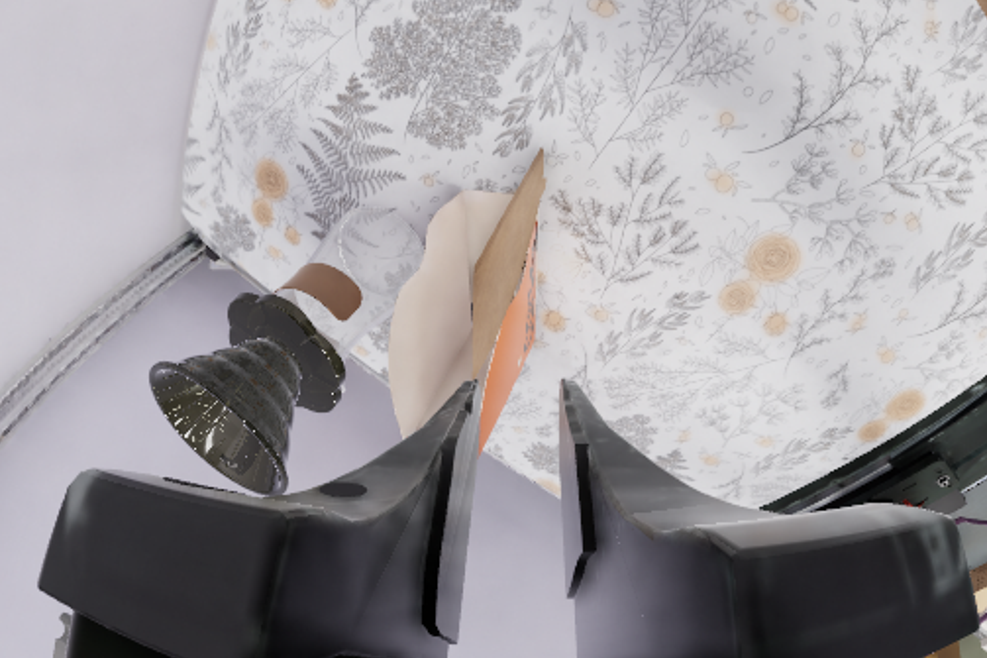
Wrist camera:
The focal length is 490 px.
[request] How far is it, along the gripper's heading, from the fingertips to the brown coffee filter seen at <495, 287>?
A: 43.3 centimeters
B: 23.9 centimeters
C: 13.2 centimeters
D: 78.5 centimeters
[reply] C
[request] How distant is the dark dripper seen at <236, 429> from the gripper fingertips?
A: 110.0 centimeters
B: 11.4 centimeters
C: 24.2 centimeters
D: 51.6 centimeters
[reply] C
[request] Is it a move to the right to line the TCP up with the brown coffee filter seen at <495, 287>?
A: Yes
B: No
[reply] B
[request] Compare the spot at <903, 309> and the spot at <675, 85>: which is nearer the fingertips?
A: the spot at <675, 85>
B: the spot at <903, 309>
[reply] A
